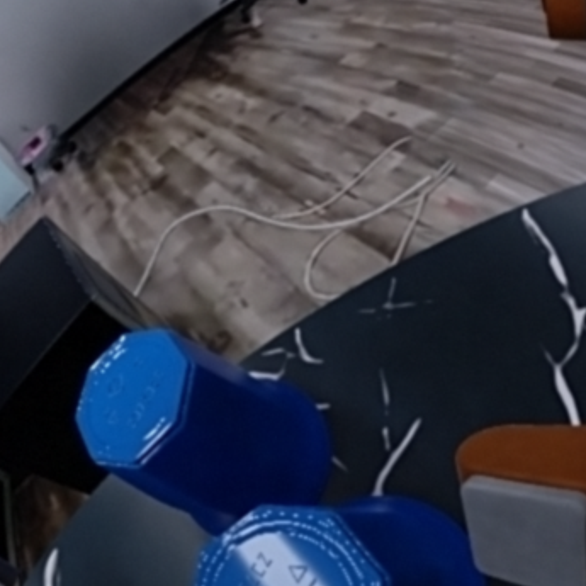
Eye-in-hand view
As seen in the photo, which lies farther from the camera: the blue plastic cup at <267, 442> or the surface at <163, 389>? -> Farther: the blue plastic cup at <267, 442>
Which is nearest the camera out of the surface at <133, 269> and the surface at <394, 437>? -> The surface at <394, 437> is nearer.
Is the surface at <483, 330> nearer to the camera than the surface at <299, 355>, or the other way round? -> Closer: the surface at <483, 330>
